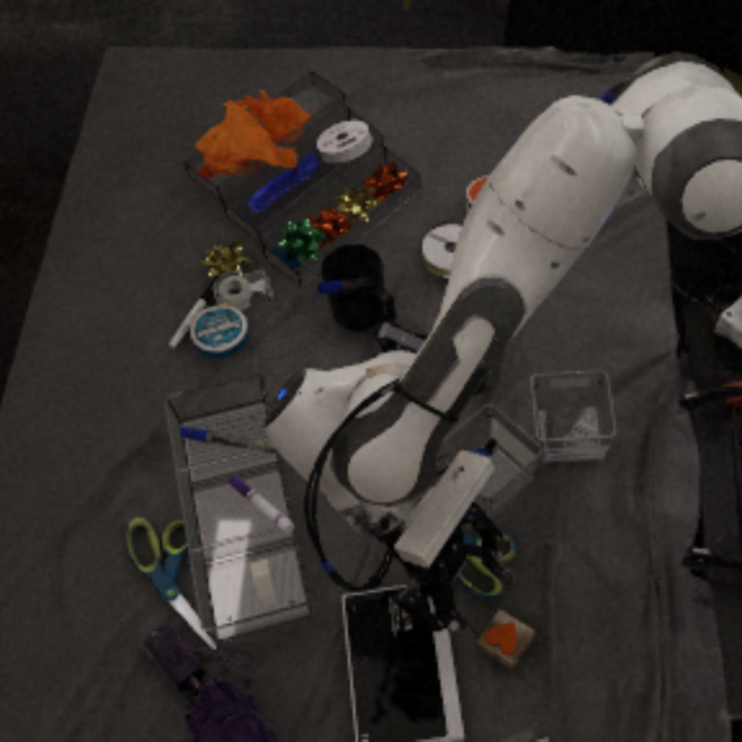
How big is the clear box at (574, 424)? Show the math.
Actual size ≈ 11.6 cm
Edges: (570, 371), (577, 460)
Apparent size = sqrt((577 - 570)^2 + (460 - 371)^2) = 89 px
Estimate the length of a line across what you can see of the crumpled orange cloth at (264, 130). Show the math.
Actual size ≈ 14.8 cm
Edges: (198, 140), (301, 125)
Apparent size = sqrt((301 - 198)^2 + (140 - 125)^2) = 104 px
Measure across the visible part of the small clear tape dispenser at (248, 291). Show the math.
Actual size ≈ 7.9 cm
Edges: (213, 291), (269, 291)
Apparent size = 269 - 213 = 56 px
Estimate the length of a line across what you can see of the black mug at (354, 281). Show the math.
Actual size ≈ 12.2 cm
Edges: (343, 244), (369, 329)
Apparent size = sqrt((369 - 343)^2 + (329 - 244)^2) = 89 px
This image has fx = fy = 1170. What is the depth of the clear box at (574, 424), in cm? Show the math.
Depth = focal length * actual size / apparent size = 1170 * 11.6 / 89 = 152.5 cm
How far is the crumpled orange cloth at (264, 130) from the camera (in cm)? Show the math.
Depth = focal length * actual size / apparent size = 1170 * 14.8 / 104 = 166.5 cm
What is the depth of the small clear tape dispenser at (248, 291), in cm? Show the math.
Depth = focal length * actual size / apparent size = 1170 * 7.9 / 56 = 165.1 cm
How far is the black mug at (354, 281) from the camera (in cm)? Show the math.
Depth = focal length * actual size / apparent size = 1170 * 12.2 / 89 = 160.4 cm
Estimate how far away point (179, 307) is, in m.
1.663
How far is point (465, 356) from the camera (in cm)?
103.5
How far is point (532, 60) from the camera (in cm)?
192.6
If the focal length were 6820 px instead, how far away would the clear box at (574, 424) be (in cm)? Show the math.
Depth = focal length * actual size / apparent size = 6820 * 11.6 / 89 = 888.9 cm
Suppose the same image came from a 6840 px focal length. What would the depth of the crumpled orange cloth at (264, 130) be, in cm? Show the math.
Depth = focal length * actual size / apparent size = 6840 * 14.8 / 104 = 973.4 cm
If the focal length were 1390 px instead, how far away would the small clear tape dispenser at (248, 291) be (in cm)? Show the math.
Depth = focal length * actual size / apparent size = 1390 * 7.9 / 56 = 196.1 cm
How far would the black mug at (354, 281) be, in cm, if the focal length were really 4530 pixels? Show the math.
Depth = focal length * actual size / apparent size = 4530 * 12.2 / 89 = 621.0 cm
